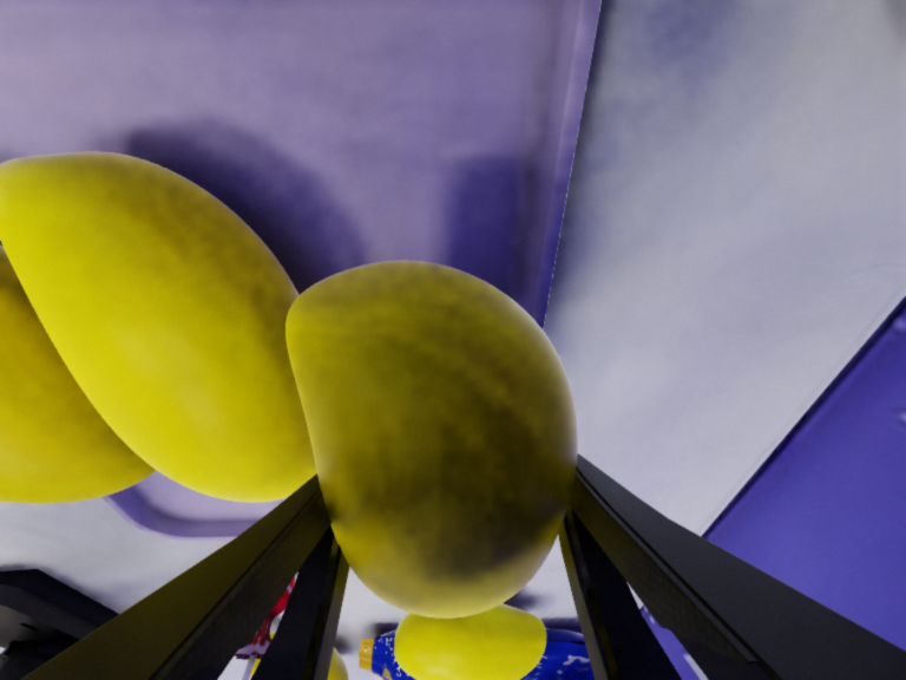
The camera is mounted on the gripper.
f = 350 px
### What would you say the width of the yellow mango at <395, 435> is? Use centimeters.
I'd put it at 5.0 cm.

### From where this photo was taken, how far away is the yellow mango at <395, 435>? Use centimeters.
Its depth is about 5.4 cm.

